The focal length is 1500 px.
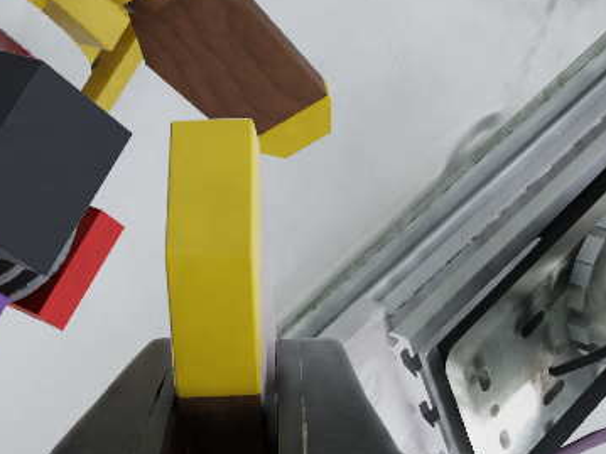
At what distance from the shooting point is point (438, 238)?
2.201 ft

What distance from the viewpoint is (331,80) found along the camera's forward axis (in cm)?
58.8

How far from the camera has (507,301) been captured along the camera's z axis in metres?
0.631

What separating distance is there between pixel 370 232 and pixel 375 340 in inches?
1.85

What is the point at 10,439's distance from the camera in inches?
20.48

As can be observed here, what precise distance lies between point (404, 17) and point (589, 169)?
134 millimetres

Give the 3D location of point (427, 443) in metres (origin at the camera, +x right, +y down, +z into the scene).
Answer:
(0.056, 0.096, 0.667)

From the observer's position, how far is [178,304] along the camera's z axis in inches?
4.76

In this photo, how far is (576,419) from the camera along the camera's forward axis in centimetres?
69.1

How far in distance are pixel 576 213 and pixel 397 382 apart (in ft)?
0.371

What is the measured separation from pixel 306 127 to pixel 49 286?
8.6cm

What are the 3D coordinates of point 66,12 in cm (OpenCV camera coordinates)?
(-4.8, -4.4, 31.0)

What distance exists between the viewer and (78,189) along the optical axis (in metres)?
0.266

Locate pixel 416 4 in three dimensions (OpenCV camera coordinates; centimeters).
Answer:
(4.6, -9.1, 61.1)

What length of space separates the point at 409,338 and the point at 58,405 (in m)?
0.161

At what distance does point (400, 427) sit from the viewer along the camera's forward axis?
0.656 metres

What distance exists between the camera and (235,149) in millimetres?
126
